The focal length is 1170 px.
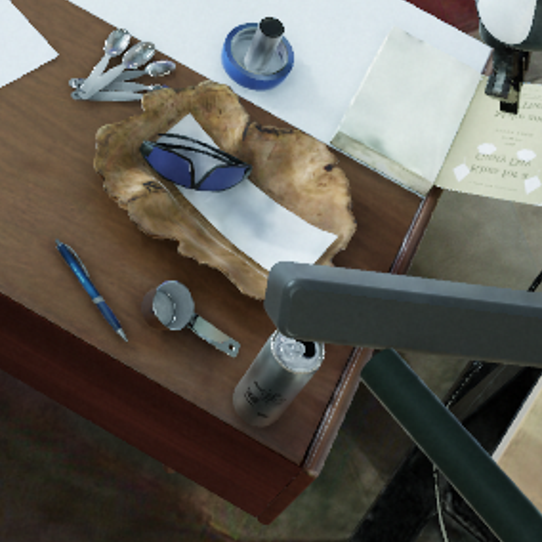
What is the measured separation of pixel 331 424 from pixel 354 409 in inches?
19.65

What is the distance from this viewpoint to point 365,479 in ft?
5.730

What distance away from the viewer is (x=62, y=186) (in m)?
1.351

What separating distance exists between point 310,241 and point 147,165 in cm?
21.0

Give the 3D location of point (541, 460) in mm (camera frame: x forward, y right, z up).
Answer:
(1016, 226, -158)

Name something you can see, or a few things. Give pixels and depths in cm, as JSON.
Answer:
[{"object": "yellow paperback book", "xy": [426, 144], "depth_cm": 148.6}, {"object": "brown bowl", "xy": [159, 212], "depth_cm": 132.8}, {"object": "silver scoop", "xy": [157, 302], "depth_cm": 130.5}]

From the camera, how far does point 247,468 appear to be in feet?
4.410

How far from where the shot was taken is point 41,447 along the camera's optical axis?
5.357 ft

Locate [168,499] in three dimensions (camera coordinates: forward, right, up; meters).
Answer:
(1.652, -0.141, -0.311)

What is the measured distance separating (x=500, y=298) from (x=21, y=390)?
3.871ft

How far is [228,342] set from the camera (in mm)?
1316

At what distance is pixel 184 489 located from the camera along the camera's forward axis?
1664 mm

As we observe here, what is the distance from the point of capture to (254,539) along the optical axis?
65.43 inches

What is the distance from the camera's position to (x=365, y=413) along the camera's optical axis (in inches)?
70.62

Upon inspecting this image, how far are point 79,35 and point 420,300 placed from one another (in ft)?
3.264
